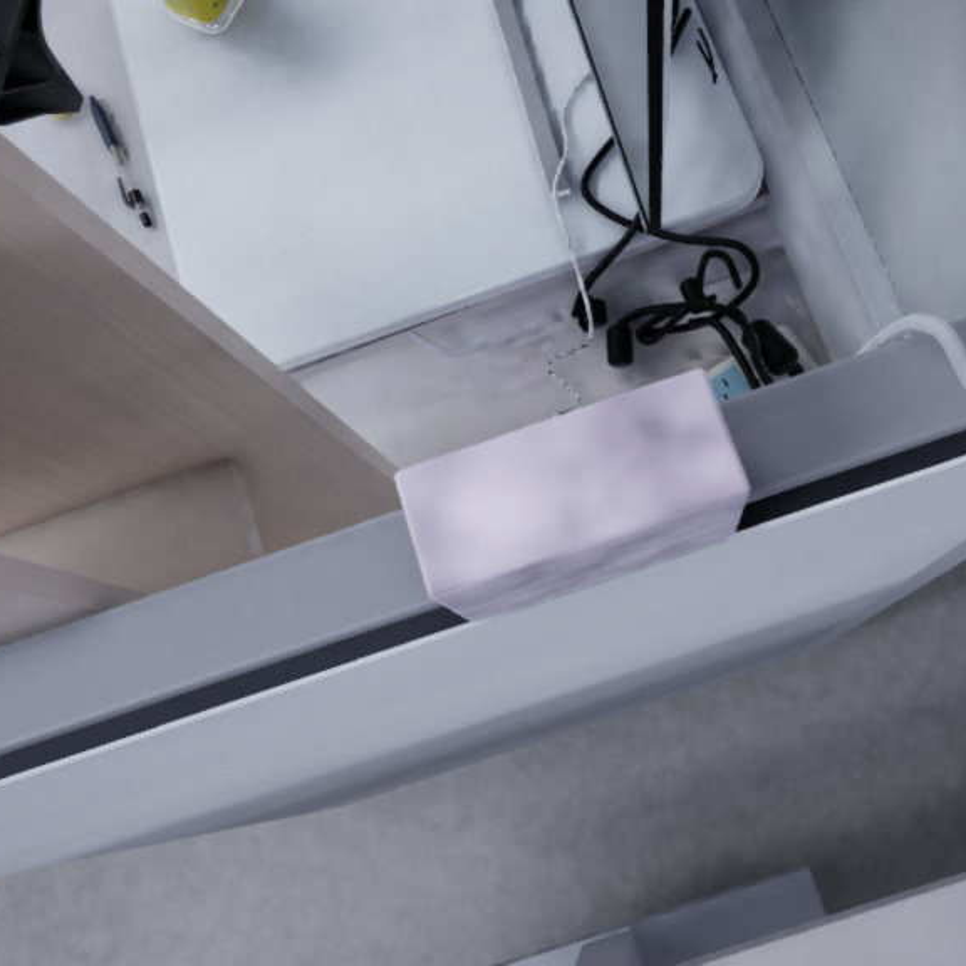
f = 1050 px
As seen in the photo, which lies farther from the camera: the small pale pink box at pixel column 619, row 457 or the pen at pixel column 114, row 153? the pen
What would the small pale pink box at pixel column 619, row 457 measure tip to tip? 0.091 m
